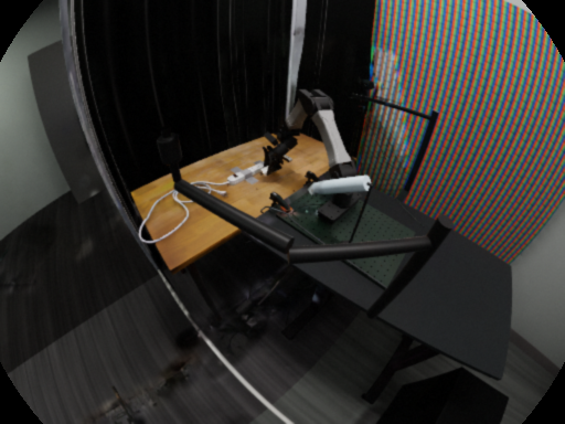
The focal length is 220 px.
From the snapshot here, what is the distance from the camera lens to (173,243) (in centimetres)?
75.7

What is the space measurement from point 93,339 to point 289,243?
1735mm

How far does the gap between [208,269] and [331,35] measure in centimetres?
178.5

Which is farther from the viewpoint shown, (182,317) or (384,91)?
(182,317)

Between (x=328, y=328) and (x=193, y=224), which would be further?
(x=328, y=328)

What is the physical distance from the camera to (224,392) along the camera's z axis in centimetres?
90.8

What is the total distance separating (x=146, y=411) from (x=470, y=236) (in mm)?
2257

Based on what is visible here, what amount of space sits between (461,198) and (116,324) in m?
2.396

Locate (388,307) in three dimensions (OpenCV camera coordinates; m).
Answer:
(0.300, 0.269, 0.530)

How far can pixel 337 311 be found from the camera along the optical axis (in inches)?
52.22

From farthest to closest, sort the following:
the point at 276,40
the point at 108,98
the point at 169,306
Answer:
the point at 169,306 > the point at 276,40 > the point at 108,98

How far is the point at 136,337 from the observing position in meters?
1.061

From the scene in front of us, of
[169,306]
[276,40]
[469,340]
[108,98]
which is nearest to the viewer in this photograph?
[469,340]

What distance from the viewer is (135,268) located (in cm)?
144.9

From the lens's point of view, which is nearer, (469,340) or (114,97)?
(469,340)

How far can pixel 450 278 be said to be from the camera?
1.930 ft

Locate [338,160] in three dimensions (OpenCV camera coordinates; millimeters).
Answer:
(177, -163, 672)

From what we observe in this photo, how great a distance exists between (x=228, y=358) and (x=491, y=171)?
1822mm

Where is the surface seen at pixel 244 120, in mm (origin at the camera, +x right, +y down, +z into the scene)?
(-249, -597, 1346)

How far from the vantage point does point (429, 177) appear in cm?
111.9

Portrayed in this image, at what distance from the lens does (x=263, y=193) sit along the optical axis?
0.998 m

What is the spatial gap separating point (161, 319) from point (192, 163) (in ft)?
3.385

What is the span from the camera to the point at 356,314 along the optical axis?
4.300 feet
